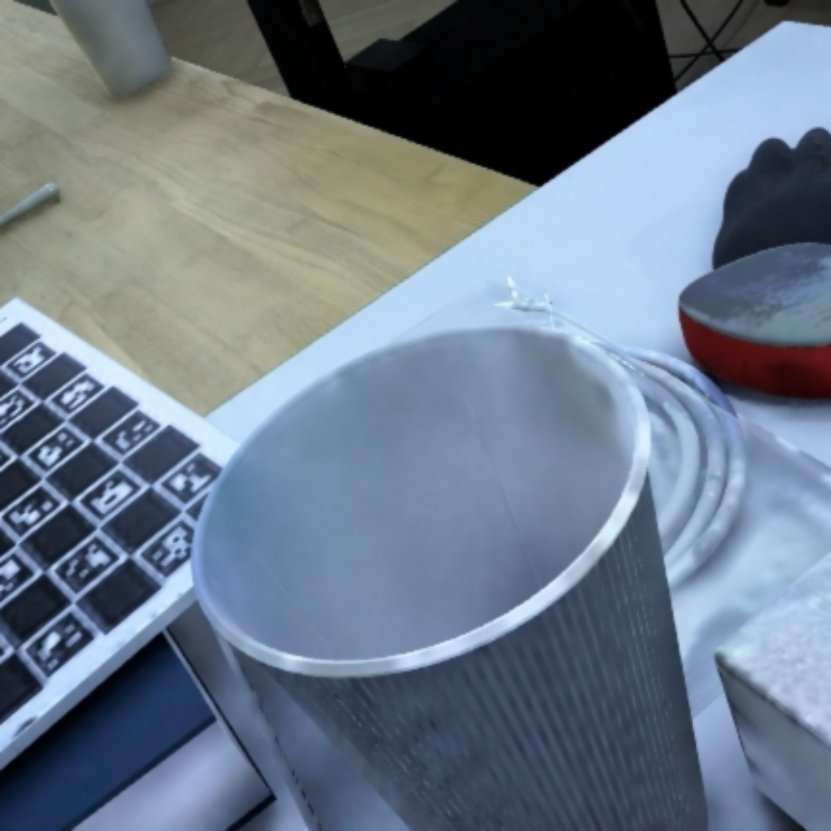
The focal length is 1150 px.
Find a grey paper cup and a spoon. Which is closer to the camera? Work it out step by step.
Grey paper cup: at (481, 622), depth: about 31.2 cm
Spoon: at (49, 189), depth: about 92.6 cm
Comparison: 31.2 < 92.6
Closer to the camera: grey paper cup
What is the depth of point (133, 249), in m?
0.807
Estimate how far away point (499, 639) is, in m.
0.197
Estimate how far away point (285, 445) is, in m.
0.268
